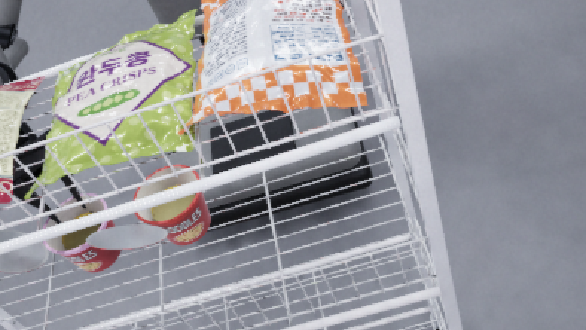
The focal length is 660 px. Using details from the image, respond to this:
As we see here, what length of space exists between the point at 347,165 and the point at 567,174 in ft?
1.57

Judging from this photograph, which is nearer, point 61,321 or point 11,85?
point 11,85

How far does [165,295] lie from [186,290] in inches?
2.10

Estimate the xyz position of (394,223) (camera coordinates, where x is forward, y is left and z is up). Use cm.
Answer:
(151.2, -23.1, -13.3)

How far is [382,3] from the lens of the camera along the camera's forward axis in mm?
438

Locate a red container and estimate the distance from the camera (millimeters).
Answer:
[195, 229], 847 millimeters

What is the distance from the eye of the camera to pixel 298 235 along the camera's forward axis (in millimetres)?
1564

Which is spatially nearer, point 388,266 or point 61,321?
point 388,266

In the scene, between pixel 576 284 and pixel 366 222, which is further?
pixel 366 222

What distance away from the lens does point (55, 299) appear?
164.3 centimetres

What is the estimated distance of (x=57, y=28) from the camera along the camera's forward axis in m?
2.50

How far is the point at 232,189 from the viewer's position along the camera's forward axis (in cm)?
148.6

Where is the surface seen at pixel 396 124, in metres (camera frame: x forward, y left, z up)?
(0.531, -0.083, 0.033)

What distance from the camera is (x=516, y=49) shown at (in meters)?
1.75

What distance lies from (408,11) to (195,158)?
0.84 metres

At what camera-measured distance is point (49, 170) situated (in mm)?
575

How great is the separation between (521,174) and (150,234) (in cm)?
100.0

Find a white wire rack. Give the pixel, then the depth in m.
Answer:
[403, 86], 0.497 m

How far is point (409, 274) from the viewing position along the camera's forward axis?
4.662 feet
